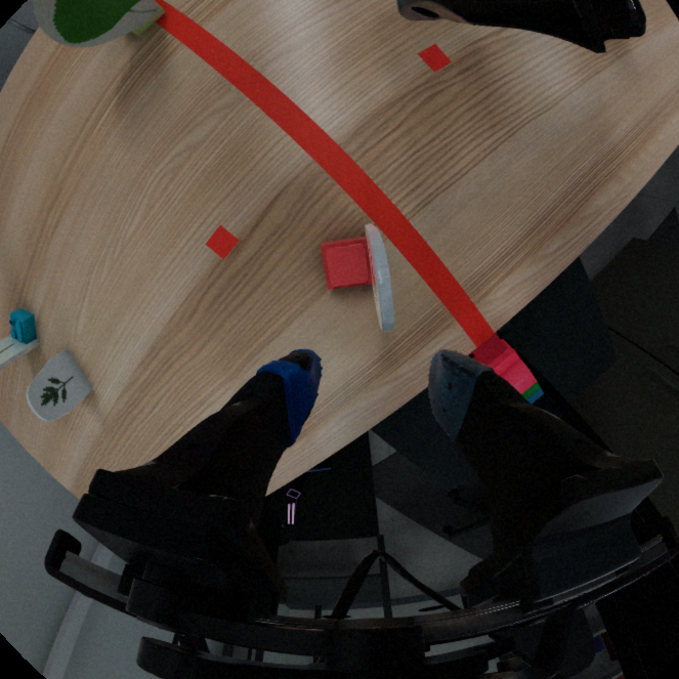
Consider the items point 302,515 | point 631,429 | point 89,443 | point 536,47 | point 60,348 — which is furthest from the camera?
point 302,515

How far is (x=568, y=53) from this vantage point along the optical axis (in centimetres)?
14.3

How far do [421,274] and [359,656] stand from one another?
23.6cm

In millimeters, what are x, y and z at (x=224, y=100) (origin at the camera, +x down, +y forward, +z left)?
(-176, 179, 87)

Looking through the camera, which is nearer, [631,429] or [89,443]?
[89,443]

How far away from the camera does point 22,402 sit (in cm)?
30.6

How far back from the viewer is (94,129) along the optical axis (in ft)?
0.58

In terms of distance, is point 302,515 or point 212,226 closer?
point 212,226

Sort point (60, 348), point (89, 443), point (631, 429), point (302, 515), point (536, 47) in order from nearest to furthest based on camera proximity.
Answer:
point (536, 47) < point (60, 348) < point (89, 443) < point (631, 429) < point (302, 515)

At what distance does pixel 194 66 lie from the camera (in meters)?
0.16

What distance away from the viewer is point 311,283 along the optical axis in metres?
0.24

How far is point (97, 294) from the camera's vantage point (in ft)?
0.79

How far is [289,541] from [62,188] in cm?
191.4

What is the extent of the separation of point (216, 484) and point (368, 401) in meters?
0.23

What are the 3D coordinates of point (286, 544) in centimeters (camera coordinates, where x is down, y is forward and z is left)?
(121.4, 160.6, 32.4)

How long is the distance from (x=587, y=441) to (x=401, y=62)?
0.25 meters

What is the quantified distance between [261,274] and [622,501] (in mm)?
242

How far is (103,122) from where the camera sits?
0.18 metres

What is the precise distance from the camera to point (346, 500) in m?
1.26

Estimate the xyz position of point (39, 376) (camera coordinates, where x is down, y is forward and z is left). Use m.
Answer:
(0.040, 0.220, 0.305)

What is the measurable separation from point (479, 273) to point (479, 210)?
5.1 cm

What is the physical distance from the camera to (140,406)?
29.1 cm

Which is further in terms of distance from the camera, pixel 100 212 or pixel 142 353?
pixel 142 353
